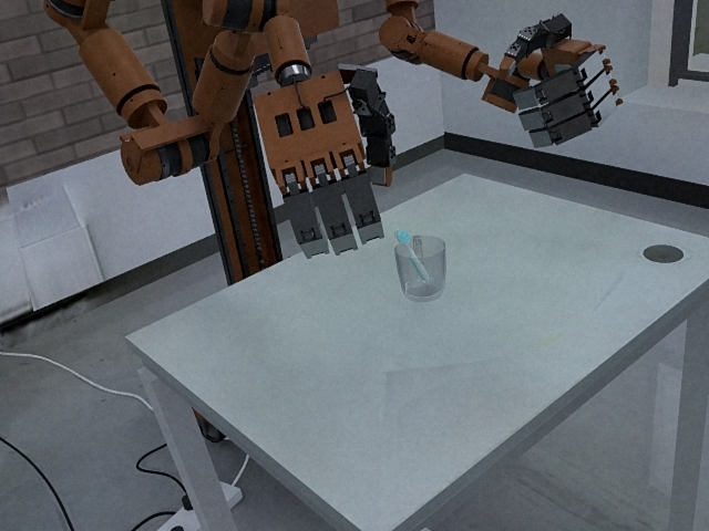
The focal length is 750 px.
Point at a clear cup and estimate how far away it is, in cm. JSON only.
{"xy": [418, 277], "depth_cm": 114.4}
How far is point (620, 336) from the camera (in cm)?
103.3
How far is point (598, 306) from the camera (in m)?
1.105
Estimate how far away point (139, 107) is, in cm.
121.0
